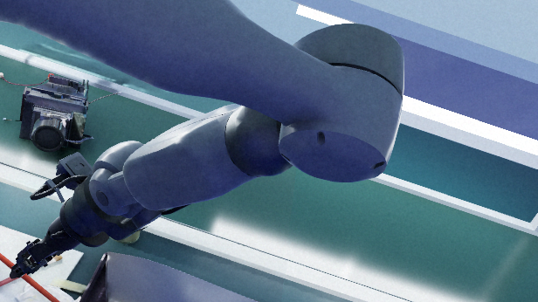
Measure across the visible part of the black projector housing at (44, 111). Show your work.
Actual size ≈ 14.8 cm
Opposite edges: (20, 108), (86, 118)
Size in pixels = √((86 - 20)² + (118 - 108)²) = 67 px
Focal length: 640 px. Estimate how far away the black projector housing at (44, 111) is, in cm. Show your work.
Depth = focal length × actual size / size in pixels = 640 × 14.8 / 67 = 141.4 cm
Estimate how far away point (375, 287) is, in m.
1.321
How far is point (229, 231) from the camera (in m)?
1.339
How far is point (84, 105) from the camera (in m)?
1.409
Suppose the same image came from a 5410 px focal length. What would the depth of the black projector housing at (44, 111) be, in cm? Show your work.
Depth = focal length × actual size / size in pixels = 5410 × 14.8 / 67 = 1195.0 cm
